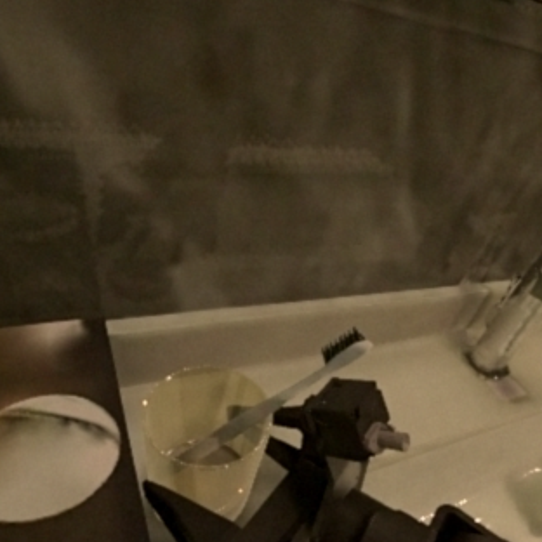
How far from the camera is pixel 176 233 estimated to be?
299 mm

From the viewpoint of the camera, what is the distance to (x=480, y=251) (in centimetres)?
43.3

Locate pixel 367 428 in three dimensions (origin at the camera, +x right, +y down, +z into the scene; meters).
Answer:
(0.039, 0.065, 0.150)

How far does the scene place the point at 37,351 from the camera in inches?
10.16

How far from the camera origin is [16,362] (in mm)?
249

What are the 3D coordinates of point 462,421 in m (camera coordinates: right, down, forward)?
(0.187, 0.153, 0.361)

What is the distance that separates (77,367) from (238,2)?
0.22 m

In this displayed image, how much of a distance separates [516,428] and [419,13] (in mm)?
449

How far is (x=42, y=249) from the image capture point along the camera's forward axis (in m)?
0.27

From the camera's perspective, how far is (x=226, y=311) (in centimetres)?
34.9

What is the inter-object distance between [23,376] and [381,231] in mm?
281

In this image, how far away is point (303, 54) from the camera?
266mm

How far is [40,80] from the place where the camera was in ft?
0.76
